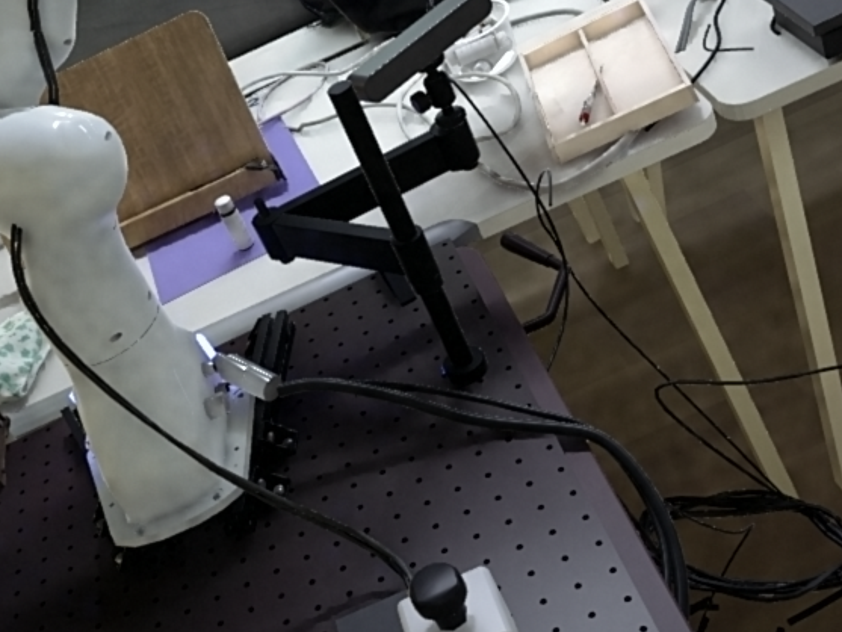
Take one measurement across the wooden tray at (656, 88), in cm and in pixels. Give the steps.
Actual size ≈ 17.8 cm
Edges: (535, 104), (667, 44)
Size in pixels = sqrt((667 - 535)^2 + (104 - 44)^2) = 145 px
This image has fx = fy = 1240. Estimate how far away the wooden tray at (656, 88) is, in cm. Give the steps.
Depth = focal length * actual size / size in pixels = 1240 * 17.8 / 145 = 152.2 cm
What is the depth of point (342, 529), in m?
1.050
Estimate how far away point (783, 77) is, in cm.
146.9
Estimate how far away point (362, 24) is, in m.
1.996
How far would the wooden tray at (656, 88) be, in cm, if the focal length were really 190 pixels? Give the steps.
Depth = focal length * actual size / size in pixels = 190 * 17.8 / 145 = 23.3 cm
